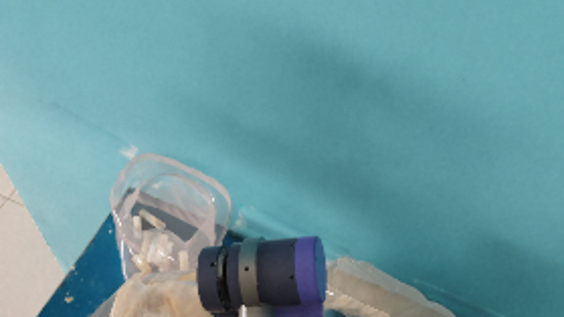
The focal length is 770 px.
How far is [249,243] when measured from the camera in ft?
2.179

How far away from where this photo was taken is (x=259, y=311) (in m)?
0.652

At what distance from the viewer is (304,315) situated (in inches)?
25.73

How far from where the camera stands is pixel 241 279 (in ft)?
2.122

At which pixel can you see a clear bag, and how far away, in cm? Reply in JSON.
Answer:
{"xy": [158, 186], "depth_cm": 114.2}

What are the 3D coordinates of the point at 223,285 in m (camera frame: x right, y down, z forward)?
(-0.049, 0.109, 0.665)

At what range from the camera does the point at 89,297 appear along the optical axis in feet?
3.760

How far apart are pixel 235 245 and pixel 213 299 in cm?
5.0

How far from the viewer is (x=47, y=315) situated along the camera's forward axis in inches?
44.61

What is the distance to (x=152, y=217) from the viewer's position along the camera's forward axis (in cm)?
120.0

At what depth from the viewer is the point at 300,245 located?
65.3 centimetres

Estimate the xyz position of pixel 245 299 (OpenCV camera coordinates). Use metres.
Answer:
(-0.029, 0.119, 0.650)
